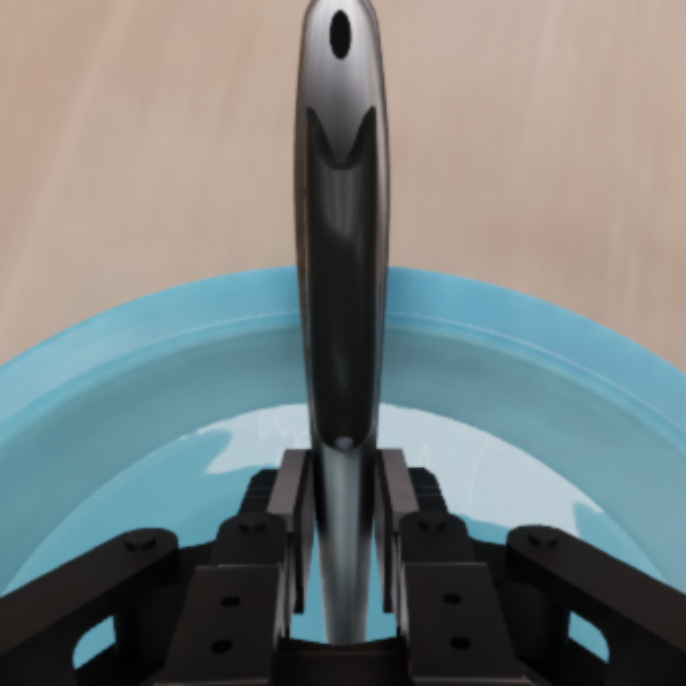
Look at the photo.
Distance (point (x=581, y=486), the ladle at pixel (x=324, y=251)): 0.11 metres.
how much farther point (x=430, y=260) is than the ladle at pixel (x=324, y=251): 0.13 metres.
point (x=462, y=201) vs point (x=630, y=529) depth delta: 0.09 metres.
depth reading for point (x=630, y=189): 0.27 metres.
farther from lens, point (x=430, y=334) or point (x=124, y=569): Point (x=430, y=334).
